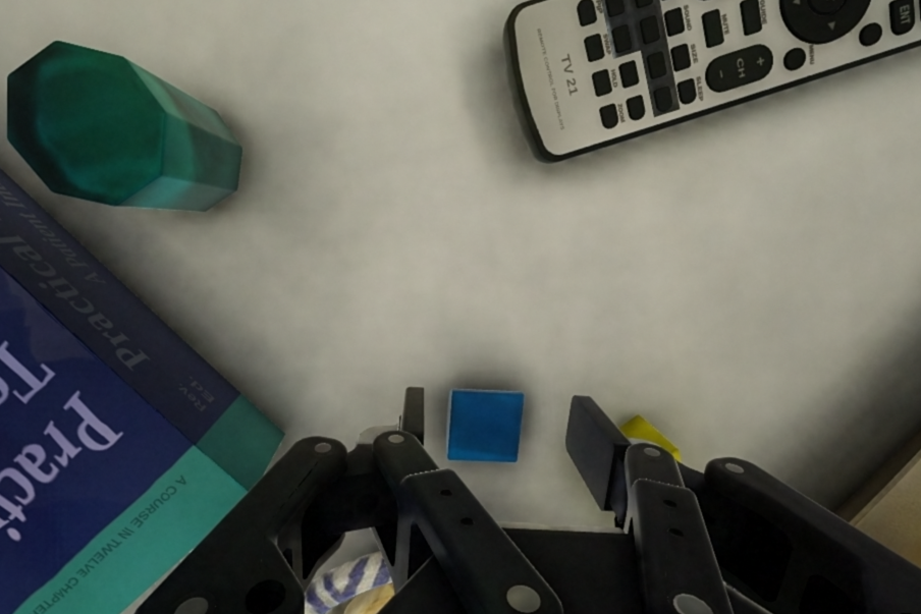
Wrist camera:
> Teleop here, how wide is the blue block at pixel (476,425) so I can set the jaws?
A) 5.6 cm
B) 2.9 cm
B) 2.9 cm
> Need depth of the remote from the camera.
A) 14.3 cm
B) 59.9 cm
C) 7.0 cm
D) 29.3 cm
A) 14.3 cm
